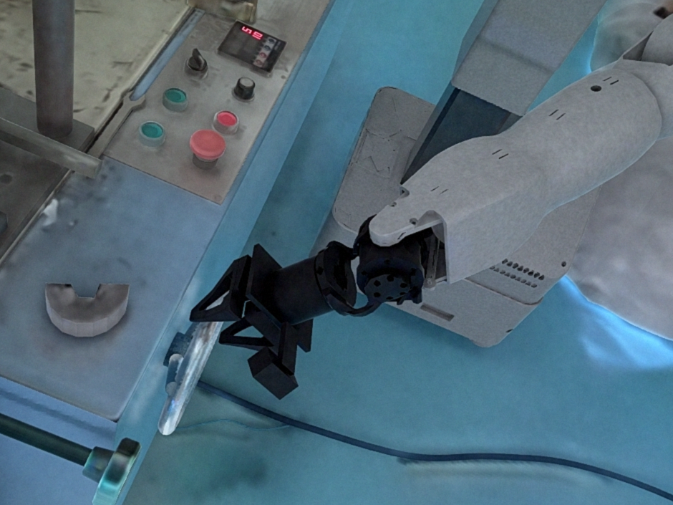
[INFO] depth to the grey wrench near (x=119, y=122): 82.2 cm
[INFO] the grey wrench near (x=119, y=122) / the shiny handwheel near (x=181, y=359) distance: 27.8 cm
[INFO] distance from the spot at pixel (x=376, y=248) to the spot at pixel (x=545, y=11): 75.3 cm
[INFO] depth of the red stop button near (x=209, y=143): 80.6 cm
